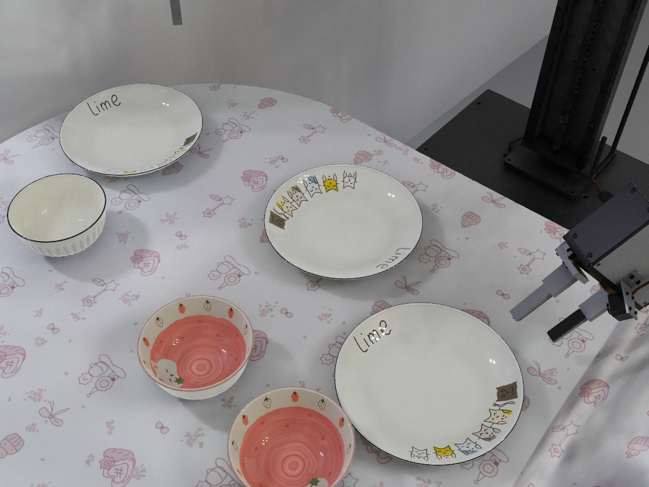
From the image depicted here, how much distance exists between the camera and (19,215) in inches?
38.67

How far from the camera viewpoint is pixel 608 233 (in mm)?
738

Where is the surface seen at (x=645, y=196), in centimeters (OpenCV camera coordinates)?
(65.1, -9.6, 157.5)

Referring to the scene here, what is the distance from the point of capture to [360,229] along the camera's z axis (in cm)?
101.7

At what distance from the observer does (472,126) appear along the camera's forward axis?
67.71 inches

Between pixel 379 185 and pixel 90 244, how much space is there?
15.16 inches

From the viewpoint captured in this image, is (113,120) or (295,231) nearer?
(295,231)

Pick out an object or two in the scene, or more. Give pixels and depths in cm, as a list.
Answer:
- pink strawberry bowl [203,340]: 89.2 cm
- white ribbed bowl [46,215]: 101.6 cm
- white cartoon plate [150,134]: 114.5 cm

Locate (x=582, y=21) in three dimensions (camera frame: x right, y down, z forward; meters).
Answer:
(0.465, -0.401, 1.401)

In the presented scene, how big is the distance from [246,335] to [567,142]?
976mm

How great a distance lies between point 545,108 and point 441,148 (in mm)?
231

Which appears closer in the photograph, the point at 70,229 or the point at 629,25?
the point at 70,229

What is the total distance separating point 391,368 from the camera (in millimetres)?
876

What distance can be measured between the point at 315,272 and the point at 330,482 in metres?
0.27

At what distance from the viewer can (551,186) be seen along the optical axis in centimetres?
157.4

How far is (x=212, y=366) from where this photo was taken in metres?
0.87

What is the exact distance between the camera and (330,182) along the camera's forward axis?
1060mm

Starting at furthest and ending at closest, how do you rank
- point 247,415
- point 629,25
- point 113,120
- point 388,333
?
point 629,25, point 113,120, point 388,333, point 247,415
